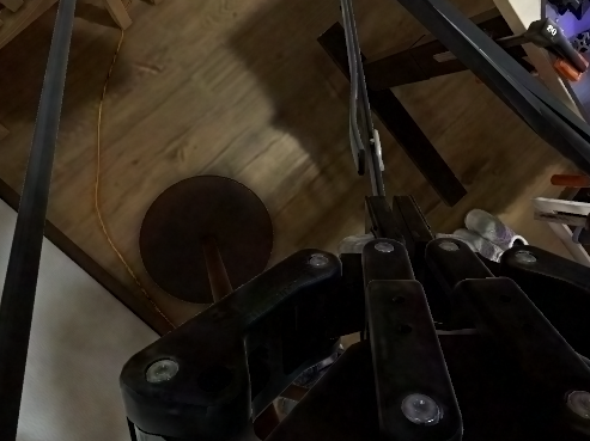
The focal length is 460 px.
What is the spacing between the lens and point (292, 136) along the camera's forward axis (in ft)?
4.720

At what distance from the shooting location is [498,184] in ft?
5.387

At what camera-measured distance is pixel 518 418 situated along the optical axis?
0.076 metres

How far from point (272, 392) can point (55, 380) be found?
0.823 metres

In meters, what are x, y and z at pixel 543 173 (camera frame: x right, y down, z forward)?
(0.932, -0.176, 1.681)

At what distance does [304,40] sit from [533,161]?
3.132ft

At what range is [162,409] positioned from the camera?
0.080 m

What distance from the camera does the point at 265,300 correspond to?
0.103 meters

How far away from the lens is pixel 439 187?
1.391 meters

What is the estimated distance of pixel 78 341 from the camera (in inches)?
37.74

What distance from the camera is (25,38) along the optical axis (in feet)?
4.035

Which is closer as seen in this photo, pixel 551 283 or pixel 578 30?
pixel 551 283

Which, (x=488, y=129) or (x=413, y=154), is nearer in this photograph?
(x=413, y=154)

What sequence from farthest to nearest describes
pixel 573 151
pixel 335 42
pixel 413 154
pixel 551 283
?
pixel 413 154
pixel 335 42
pixel 551 283
pixel 573 151

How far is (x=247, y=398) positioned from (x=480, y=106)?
168.9 cm

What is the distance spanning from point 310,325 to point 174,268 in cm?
133.4

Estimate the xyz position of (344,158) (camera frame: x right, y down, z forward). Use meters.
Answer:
(0.162, -0.205, 1.489)

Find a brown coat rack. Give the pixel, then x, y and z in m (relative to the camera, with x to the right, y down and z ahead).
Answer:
(193, 250), at (-0.301, 0.086, 1.404)
